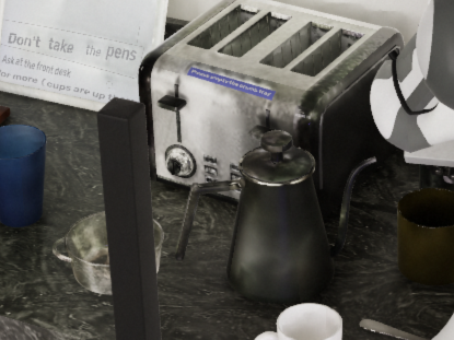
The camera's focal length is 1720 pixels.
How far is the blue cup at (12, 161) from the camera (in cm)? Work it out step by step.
Actual span ≈ 13.5 cm
Edge pixels: (12, 124), (12, 227)
Span in the image = 227 − 124 = 103 px
Distance from the camera = focal length × actual span / span in the image = 1720 × 13.5 / 103 = 225.4 cm
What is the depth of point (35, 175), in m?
2.23
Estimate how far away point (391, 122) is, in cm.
177.7
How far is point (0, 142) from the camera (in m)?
2.28
